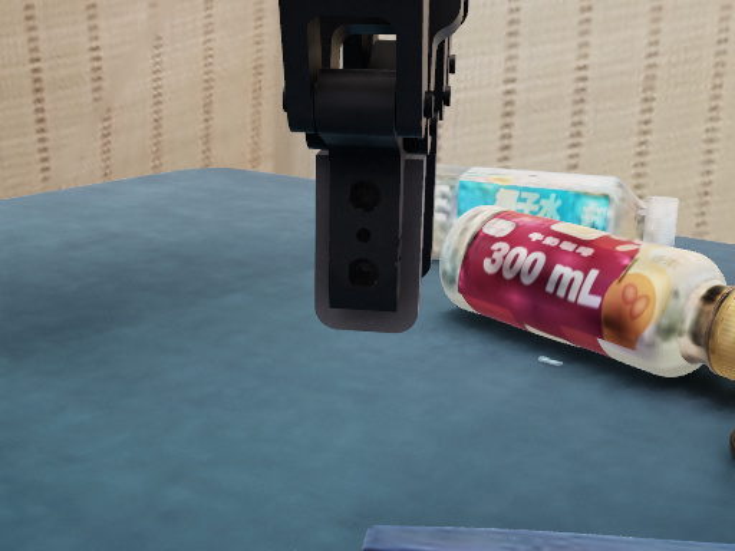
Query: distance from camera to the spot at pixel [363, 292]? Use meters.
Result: About 0.215 m.
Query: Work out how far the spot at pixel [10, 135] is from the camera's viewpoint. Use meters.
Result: About 1.126 m.
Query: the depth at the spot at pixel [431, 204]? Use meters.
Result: About 0.255 m.
